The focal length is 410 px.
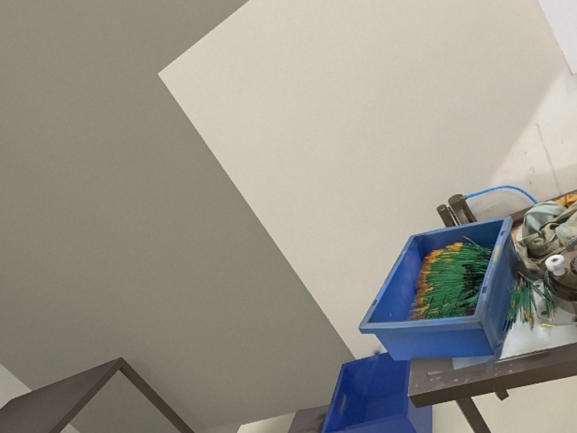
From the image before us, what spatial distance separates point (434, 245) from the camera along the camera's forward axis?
1239 millimetres

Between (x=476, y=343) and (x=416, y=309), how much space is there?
0.277m

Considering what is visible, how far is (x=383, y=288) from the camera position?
1.098 metres

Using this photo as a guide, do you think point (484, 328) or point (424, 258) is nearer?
point (484, 328)

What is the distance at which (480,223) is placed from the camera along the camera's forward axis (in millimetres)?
1120

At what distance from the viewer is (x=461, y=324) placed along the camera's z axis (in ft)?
2.666

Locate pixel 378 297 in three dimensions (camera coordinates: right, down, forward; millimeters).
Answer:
(247, 218, 1074)

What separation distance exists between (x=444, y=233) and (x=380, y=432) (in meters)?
0.869

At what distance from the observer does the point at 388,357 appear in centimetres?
185.9

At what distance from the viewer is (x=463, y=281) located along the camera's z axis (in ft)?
3.550

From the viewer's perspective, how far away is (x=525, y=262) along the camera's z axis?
0.975m

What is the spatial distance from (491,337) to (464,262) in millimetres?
289

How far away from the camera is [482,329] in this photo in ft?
2.678

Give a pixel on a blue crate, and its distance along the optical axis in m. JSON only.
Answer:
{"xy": [387, 319], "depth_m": 1.060}

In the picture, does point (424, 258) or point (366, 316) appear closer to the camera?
point (366, 316)

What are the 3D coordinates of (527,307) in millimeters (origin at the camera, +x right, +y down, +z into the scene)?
(575, 217, 899)

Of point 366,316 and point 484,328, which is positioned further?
point 366,316

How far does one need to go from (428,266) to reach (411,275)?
5.8cm
